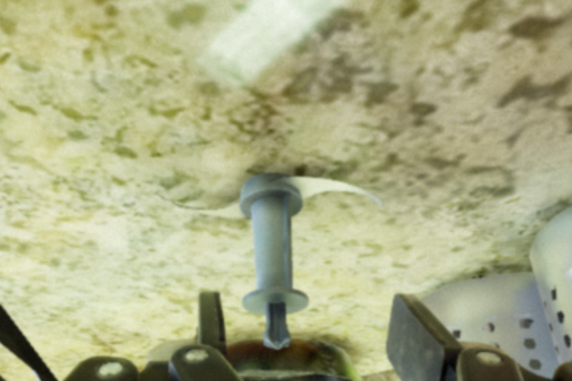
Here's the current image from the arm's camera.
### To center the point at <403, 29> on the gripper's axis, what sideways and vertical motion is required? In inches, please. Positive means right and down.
[1.2, -3.4]

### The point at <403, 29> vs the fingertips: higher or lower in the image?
higher

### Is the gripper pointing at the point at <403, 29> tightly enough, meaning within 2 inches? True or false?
false

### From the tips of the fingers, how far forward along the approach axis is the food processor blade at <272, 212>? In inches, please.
2.7

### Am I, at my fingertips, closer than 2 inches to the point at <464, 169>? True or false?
false

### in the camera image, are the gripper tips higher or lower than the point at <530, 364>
higher

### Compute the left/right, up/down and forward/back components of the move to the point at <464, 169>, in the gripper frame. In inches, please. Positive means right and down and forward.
[3.2, -1.3, 3.0]

